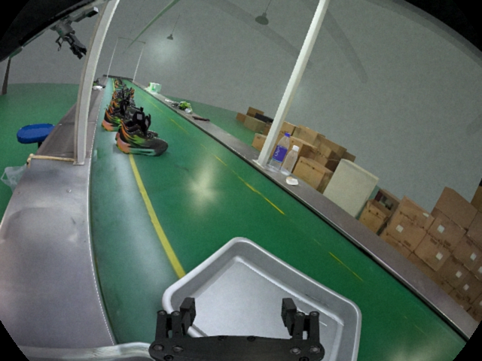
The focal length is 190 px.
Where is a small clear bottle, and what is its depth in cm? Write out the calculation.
Position in the image: (293, 158)
Edge pixels: (284, 174), (297, 145)
Size in the image = sqrt((297 - 284)^2 + (174 - 145)^2) = 32 px
True size: about 18.0 cm
Distance = focal length * true size / size in the image = 190 * 18.0 / 32 = 106.9 cm
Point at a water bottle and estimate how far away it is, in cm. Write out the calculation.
Position in the image: (279, 156)
Edge pixels: (272, 171), (288, 133)
Size in the image = sqrt((288 - 272)^2 + (171 - 133)^2) = 41 px
True size: about 23.0 cm
Distance = focal length * true size / size in the image = 190 * 23.0 / 41 = 106.6 cm
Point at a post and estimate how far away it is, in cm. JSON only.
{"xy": [79, 144], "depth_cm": 44.2}
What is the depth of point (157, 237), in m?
0.398
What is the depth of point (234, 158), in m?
1.112
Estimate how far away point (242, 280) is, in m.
0.374
